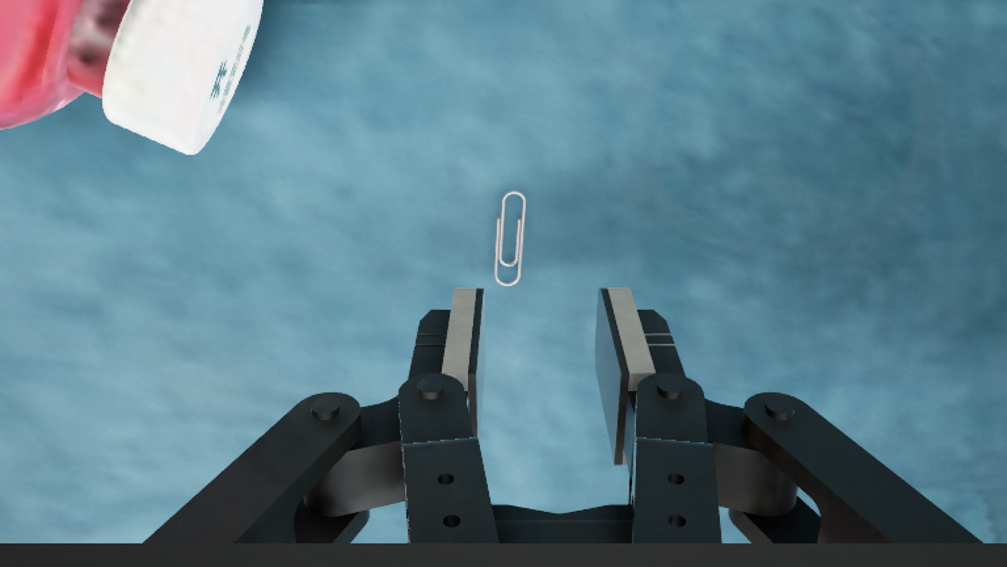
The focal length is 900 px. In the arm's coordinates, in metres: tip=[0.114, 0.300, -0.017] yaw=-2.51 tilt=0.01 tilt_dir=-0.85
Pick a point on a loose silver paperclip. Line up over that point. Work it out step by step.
Loose silver paperclip: at (498, 238)
Going straight down, the gripper lands at: (534, 238)
Error right in the picture ≈ -0.009 m
Error up in the picture ≈ 0.001 m
Picture right, in the arm's axes = (cos(yaw), sin(yaw)) = (cos(-2.51), sin(-2.51)) = (-0.807, -0.590)
Picture up, in the arm's axes = (-sin(yaw), cos(yaw)) = (0.590, -0.807)
Move = error right × picture right + error up × picture up = -0.009 × (-0.807, -0.590) + 0.001 × (0.590, -0.807) = (0.008, 0.005) m
New position = tip + move = (0.114, 0.300) + (0.008, 0.005) = (0.122, 0.305) m
Distance to move = √(0.008² + 0.005²) = 0.009 m
Already lined up (within 0.02 m)? 0.009 < 0.02, so yes
